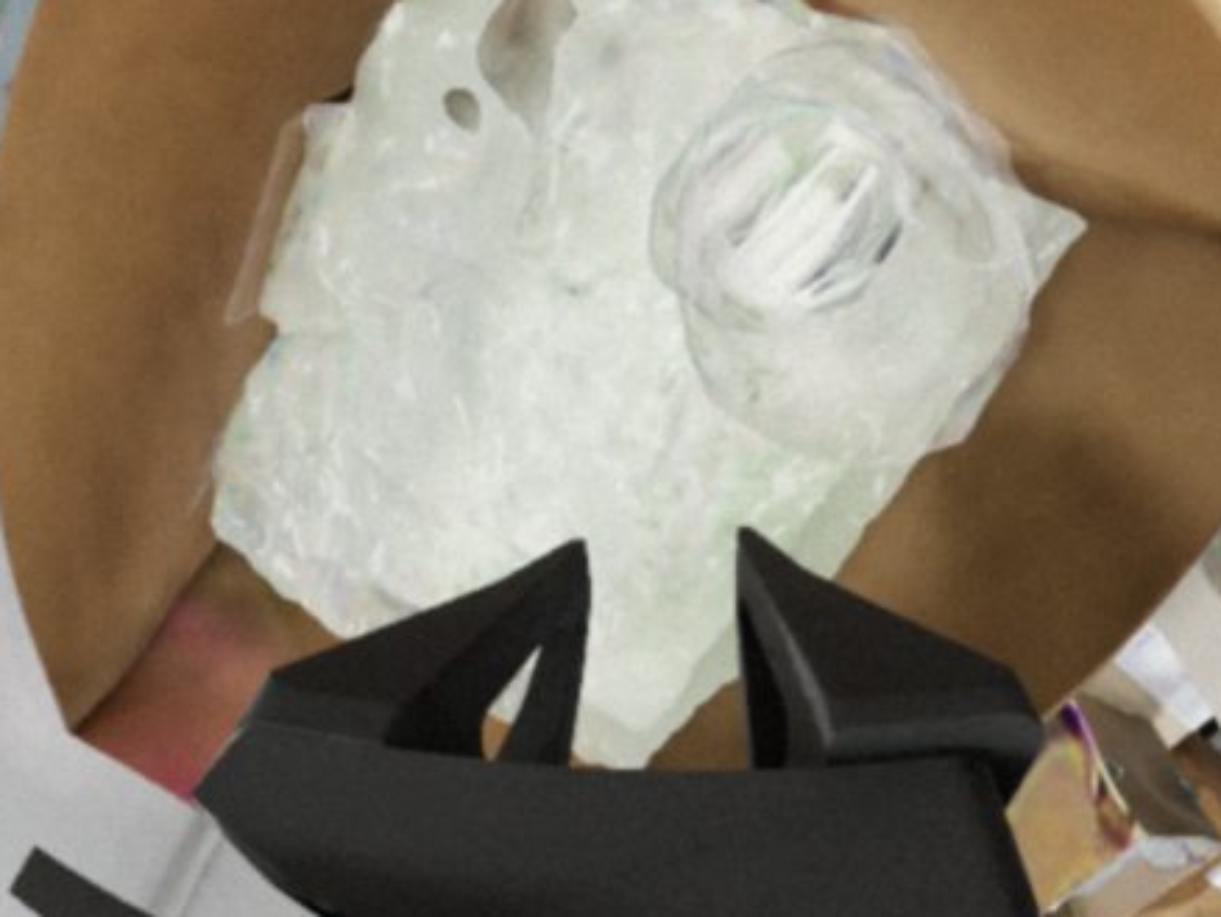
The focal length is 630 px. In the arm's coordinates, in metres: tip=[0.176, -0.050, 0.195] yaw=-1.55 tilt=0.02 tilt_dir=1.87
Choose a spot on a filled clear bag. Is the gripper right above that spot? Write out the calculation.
Filled clear bag: at (868, 235)
Going straight down, the gripper lands at: (695, 302)
Gap right in the image ≈ 0.076 m
Gap up in the image ≈ 0.047 m
Image right, in the arm's axes = (cos(yaw), sin(yaw)) = (cos(-1.55), sin(-1.55)) = (0.021, -1.000)
Image up, in the arm's axes = (-sin(yaw), cos(yaw)) = (1.000, 0.021)
Move = gap right × image right + gap up × image up = 0.076 × (0.021, -1.000) + 0.047 × (1.000, 0.021) = (0.049, -0.075) m
Goal = tip + move = (0.176, -0.050) + (0.049, -0.075) = (0.225, -0.125) m
Distance to move = √(0.049² + (-0.075)²) = 0.090 m
Lined up (within 0.02 m)? 0.090 ≥ 0.02, so no
